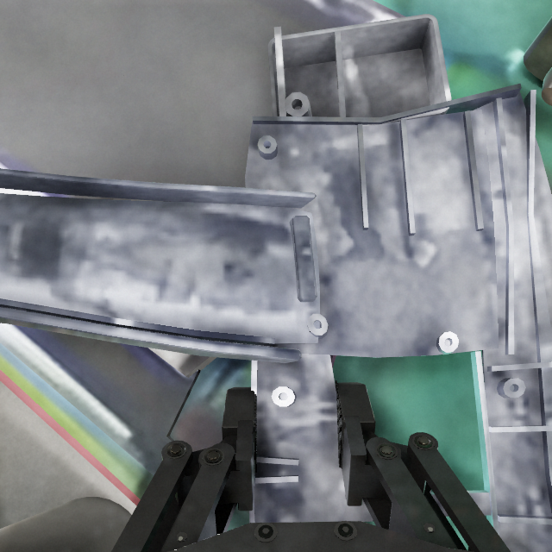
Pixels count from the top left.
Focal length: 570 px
Q1. The surface at (x=396, y=441) vs the surface at (x=460, y=168): how much deeper into the scene is the first? Answer in cm. A rough figure will do.
A1. Roughly 3 cm.

Q2. The surface at (x=190, y=191) vs the surface at (x=205, y=377): is the first one nearer the camera? True or false?
A2. True.

Q3. Guess how far the surface at (x=339, y=372) is from the lens. Answer in cm. A rough figure will do.
A3. Roughly 21 cm.

Q4. farther from camera: the surface at (x=162, y=27) or the surface at (x=34, y=185)?
A4. The surface at (x=162, y=27).

Q5. how far between the surface at (x=190, y=191) and the surface at (x=205, y=377)
Answer in cm. A rough figure will do.
A5. Roughly 8 cm.

